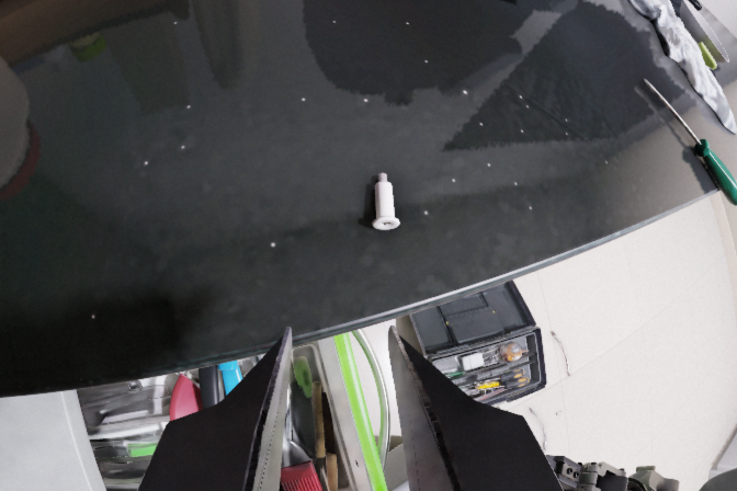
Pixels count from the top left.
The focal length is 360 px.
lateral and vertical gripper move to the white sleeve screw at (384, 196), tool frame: right: 20 millimetres / up: 13 millimetres
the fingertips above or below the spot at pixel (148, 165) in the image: below
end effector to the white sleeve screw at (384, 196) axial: 78 millimetres
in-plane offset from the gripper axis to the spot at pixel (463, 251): right: 57 millimetres / down: 11 millimetres
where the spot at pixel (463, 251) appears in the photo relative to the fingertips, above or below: above
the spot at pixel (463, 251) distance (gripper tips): 97 millimetres
